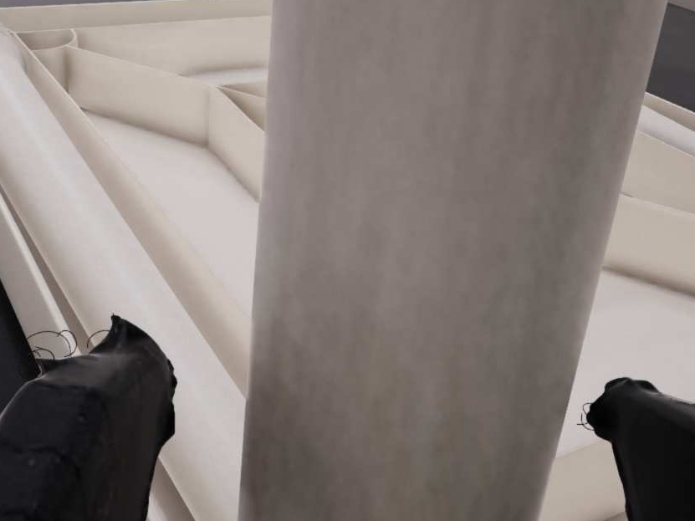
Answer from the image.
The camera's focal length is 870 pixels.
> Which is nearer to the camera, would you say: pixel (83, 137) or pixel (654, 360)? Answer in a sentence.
Pixel (654, 360) is closer to the camera.
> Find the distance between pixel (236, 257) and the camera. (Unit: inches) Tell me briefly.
Looks like 15.1 inches.
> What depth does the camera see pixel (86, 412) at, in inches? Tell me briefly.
Around 3.2 inches.
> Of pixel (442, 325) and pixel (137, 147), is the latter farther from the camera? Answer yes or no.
yes
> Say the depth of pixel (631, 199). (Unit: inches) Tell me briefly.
15.2 inches from the camera.
